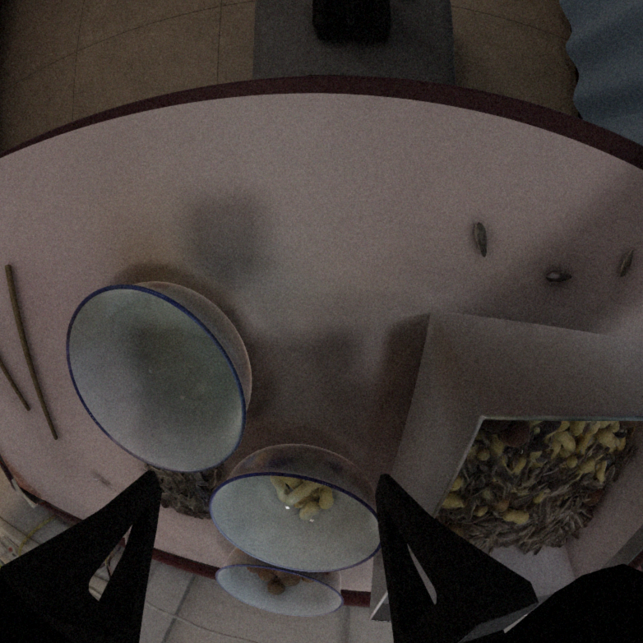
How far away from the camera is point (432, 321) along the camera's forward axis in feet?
0.707

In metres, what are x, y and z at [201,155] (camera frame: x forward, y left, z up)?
(0.202, 0.078, 0.112)

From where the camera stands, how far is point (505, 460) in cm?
23.4

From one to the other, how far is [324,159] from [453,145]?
8.1 cm

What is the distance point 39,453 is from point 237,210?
487mm

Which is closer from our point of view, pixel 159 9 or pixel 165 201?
pixel 165 201

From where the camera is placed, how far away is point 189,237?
22.4 cm

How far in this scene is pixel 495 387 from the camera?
135 mm

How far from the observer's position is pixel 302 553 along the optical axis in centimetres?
26.2

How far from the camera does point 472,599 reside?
2.14 inches

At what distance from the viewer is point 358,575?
0.354 m

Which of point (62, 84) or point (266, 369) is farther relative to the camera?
point (62, 84)

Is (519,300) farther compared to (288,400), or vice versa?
(288,400)

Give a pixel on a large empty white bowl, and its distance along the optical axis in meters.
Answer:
(191, 403), 0.252 meters

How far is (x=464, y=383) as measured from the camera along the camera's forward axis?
141mm

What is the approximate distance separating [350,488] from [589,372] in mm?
164

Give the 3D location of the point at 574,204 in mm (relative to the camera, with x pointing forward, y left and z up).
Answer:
(182, -174, 81)

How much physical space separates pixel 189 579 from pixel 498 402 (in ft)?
1.694
